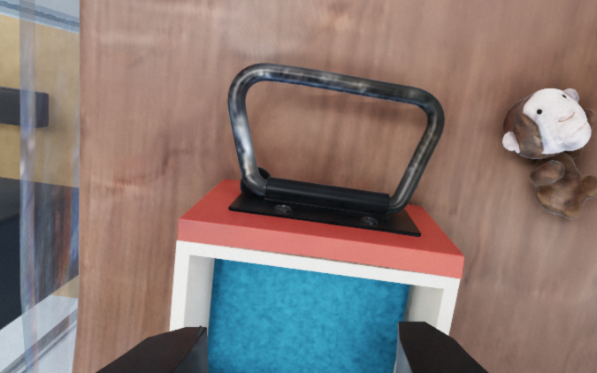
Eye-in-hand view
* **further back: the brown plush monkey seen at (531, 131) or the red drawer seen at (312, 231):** the brown plush monkey
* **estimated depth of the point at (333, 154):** 10.1 in
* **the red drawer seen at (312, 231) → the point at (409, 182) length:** 2.3 in
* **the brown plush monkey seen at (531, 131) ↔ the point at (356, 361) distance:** 5.8 in
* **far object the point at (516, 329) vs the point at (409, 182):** the point at (516, 329)
